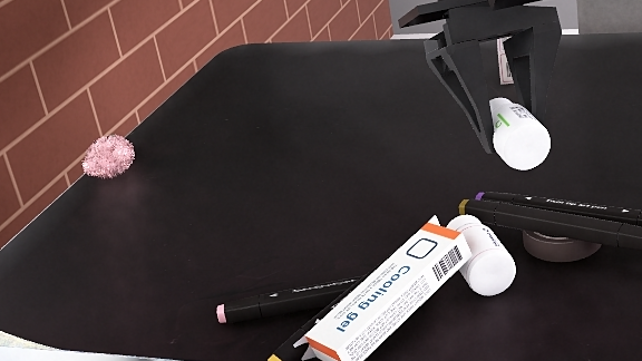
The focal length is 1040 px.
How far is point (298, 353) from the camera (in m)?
0.661
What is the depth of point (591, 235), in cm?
70.6
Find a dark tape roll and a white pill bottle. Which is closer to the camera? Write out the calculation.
Dark tape roll: at (558, 253), depth ≈ 72.2 cm
White pill bottle: at (523, 133), depth ≈ 65.6 cm
Depths: 65.6 < 72.2
Answer: white pill bottle
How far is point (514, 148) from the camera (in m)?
0.659
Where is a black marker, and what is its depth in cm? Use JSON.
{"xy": [587, 226], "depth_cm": 70.6}
